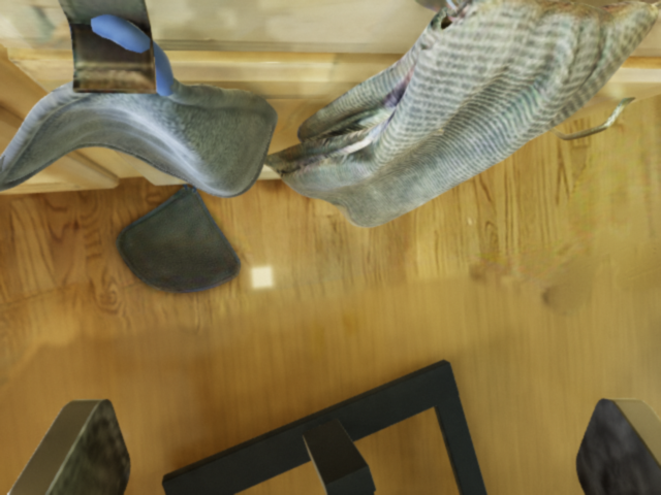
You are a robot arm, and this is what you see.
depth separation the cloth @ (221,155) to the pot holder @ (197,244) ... 64.0 centimeters
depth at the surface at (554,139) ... 114.3 centimeters
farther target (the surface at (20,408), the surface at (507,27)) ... the surface at (20,408)
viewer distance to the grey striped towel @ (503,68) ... 18.7 centimeters
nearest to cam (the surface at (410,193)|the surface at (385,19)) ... the surface at (385,19)
